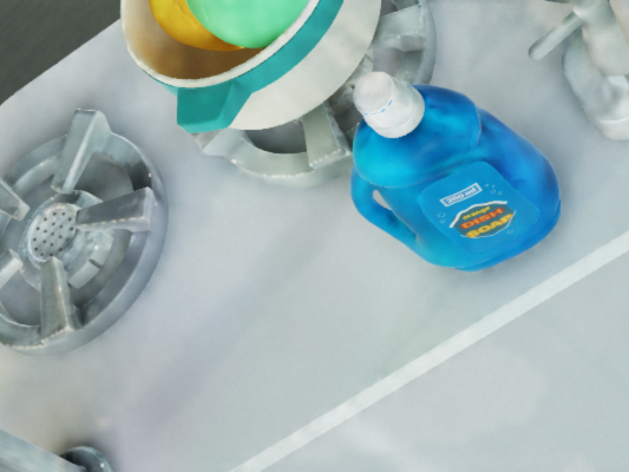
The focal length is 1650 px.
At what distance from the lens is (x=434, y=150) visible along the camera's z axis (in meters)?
0.68

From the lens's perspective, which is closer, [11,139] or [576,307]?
[576,307]

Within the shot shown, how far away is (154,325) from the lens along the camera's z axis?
0.84m

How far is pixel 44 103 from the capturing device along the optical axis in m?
0.95

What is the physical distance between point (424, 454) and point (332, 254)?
11.3 centimetres

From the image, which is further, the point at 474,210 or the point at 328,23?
the point at 328,23

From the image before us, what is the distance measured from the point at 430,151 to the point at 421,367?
127mm

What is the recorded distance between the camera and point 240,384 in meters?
0.80

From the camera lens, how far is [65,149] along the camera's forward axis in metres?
0.89

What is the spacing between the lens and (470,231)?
0.72 metres

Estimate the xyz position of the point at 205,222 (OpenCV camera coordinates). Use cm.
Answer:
(-5.6, -0.7, 85.3)

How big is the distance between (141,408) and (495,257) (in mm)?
202

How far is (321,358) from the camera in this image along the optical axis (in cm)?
78.0

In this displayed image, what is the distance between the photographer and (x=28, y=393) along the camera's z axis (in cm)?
86.7

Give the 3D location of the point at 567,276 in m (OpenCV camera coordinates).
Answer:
(0.112, 0.018, 0.737)

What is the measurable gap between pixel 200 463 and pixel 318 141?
16.5 centimetres

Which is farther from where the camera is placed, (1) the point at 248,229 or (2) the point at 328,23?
(1) the point at 248,229
